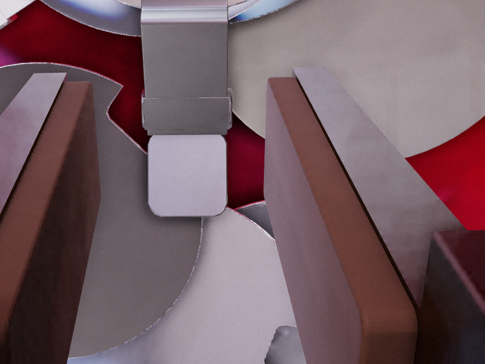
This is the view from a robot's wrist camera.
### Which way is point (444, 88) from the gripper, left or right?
Right

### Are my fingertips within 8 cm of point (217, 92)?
Yes

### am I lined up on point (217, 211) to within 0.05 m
Yes

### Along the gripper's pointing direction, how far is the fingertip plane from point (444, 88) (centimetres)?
3.8 cm

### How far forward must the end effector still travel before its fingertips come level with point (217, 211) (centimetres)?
2.7 cm

